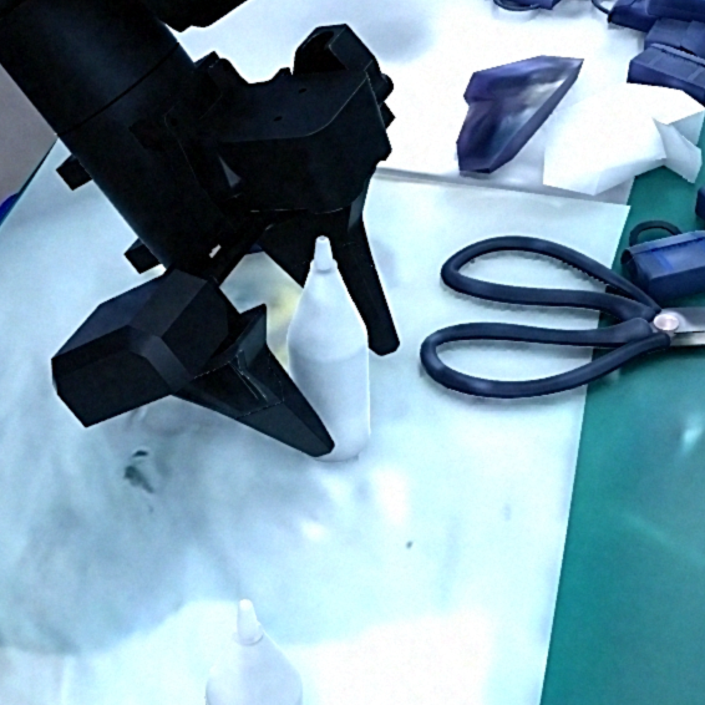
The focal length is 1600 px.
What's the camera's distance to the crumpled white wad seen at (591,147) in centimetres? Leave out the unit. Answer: 78.9
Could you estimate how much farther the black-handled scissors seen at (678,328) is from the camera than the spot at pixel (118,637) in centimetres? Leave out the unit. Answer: 10.6
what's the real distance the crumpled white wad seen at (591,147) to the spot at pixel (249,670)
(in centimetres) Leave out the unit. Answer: 38.1
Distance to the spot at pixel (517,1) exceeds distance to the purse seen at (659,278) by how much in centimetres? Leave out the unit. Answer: 20.6
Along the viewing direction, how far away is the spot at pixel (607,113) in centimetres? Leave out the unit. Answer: 80.6
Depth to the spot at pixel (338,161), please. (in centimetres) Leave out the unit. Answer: 54.7
